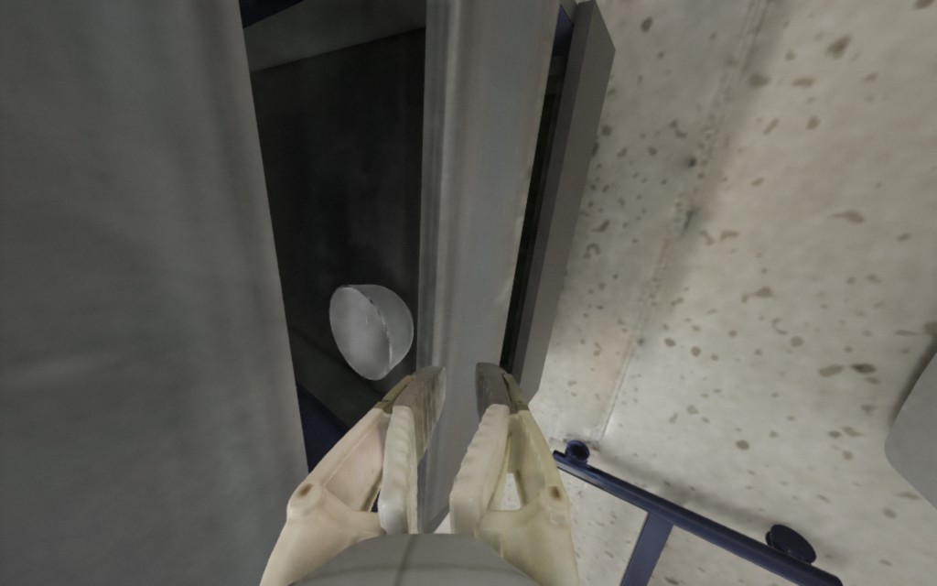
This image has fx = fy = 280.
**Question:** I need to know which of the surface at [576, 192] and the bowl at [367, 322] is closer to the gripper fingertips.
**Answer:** The bowl

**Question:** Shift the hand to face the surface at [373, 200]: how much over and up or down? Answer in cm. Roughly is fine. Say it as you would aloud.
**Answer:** Left by twelve centimetres; up by ten centimetres

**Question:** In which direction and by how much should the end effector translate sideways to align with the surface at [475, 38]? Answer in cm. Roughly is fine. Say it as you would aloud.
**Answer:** Right by one centimetre

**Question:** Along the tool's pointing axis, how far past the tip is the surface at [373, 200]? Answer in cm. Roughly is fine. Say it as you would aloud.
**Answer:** Twenty-seven centimetres

